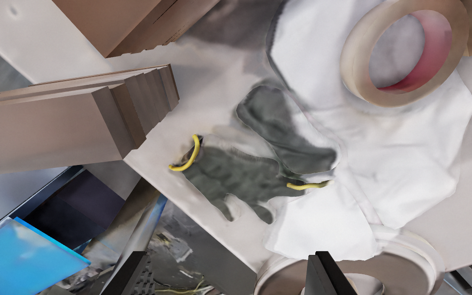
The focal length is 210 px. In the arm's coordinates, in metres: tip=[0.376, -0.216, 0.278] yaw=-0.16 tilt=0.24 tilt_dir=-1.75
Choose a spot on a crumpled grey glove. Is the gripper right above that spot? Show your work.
Crumpled grey glove: at (275, 122)
Where the gripper would land: (235, 102)
Error right in the image ≈ 0.050 m
Error up in the image ≈ -0.015 m
Image right, in the arm's axes = (cos(yaw), sin(yaw)) = (cos(-0.16), sin(-0.16)) = (0.987, -0.159)
Image up, in the arm's axes = (-sin(yaw), cos(yaw)) = (0.159, 0.987)
Move = error right × image right + error up × image up = 0.050 × (0.987, -0.159) + (-0.015) × (0.159, 0.987) = (0.047, -0.023) m
Target = tip + move = (0.376, -0.216) + (0.047, -0.023) = (0.423, -0.239) m
Length of the move = √(0.047² + (-0.023)²) = 0.052 m
Lined up (within 0.02 m)? 0.052 ≥ 0.02, so no
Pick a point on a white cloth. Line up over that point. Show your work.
White cloth: at (326, 215)
Where the gripper would land: (235, 102)
Error right in the image ≈ 0.161 m
Error up in the image ≈ -0.199 m
Image right, in the arm's axes = (cos(yaw), sin(yaw)) = (cos(-0.16), sin(-0.16)) = (0.987, -0.159)
Image up, in the arm's axes = (-sin(yaw), cos(yaw)) = (0.159, 0.987)
Move = error right × image right + error up × image up = 0.161 × (0.987, -0.159) + (-0.199) × (0.159, 0.987) = (0.127, -0.222) m
Target = tip + move = (0.376, -0.216) + (0.127, -0.222) = (0.503, -0.438) m
Length of the move = √(0.127² + (-0.222)²) = 0.256 m
Already lined up (within 0.02 m)? 0.256 ≥ 0.02, so no
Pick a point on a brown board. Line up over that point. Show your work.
Brown board: at (84, 127)
Where the gripper would land: (235, 102)
Error right in the image ≈ -0.091 m
Error up in the image ≈ 0.031 m (as if seen from straight overhead; perspective puts the point's pixel below the landing spot)
Image right, in the arm's axes = (cos(yaw), sin(yaw)) = (cos(-0.16), sin(-0.16)) = (0.987, -0.159)
Image up, in the arm's axes = (-sin(yaw), cos(yaw)) = (0.159, 0.987)
Move = error right × image right + error up × image up = -0.091 × (0.987, -0.159) + 0.031 × (0.159, 0.987) = (-0.085, 0.045) m
Target = tip + move = (0.376, -0.216) + (-0.085, 0.045) = (0.291, -0.171) m
Length of the move = √((-0.085)² + 0.045²) = 0.096 m
Already lined up (within 0.02 m)? 0.096 ≥ 0.02, so no
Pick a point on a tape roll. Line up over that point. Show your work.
Tape roll: at (363, 37)
Where the gripper would land: (235, 102)
Error right in the image ≈ 0.127 m
Error up in the image ≈ 0.079 m
Image right, in the arm's axes = (cos(yaw), sin(yaw)) = (cos(-0.16), sin(-0.16)) = (0.987, -0.159)
Image up, in the arm's axes = (-sin(yaw), cos(yaw)) = (0.159, 0.987)
Move = error right × image right + error up × image up = 0.127 × (0.987, -0.159) + 0.079 × (0.159, 0.987) = (0.138, 0.058) m
Target = tip + move = (0.376, -0.216) + (0.138, 0.058) = (0.514, -0.158) m
Length of the move = √(0.138² + 0.058²) = 0.150 m
Already lined up (within 0.02 m)? 0.150 ≥ 0.02, so no
